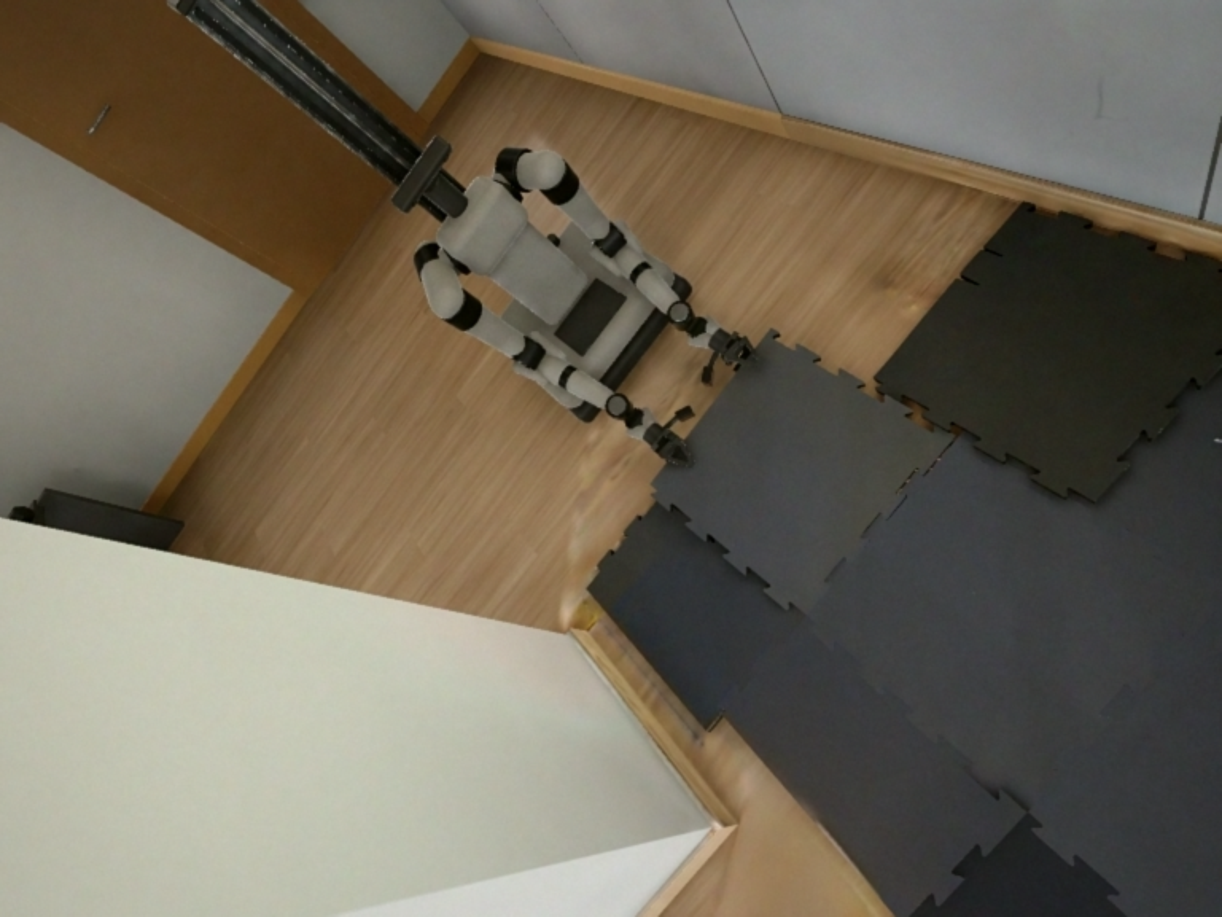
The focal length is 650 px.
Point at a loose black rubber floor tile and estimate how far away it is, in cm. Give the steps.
Location: (1041, 293)
Edge pixels: (980, 452), (1155, 242)
Size in pixels = √((1155 - 980)² + (452 - 242)²) = 273 px
Actual size ≈ 51.3 cm
Distance = focal length × actual size / size in pixels = 650 × 51.3 / 273 = 122.1 cm
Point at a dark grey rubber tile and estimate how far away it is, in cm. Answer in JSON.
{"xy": [960, 556], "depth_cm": 125.4}
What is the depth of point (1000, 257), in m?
1.386
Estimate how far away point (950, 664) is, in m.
1.203
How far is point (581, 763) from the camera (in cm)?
115.9
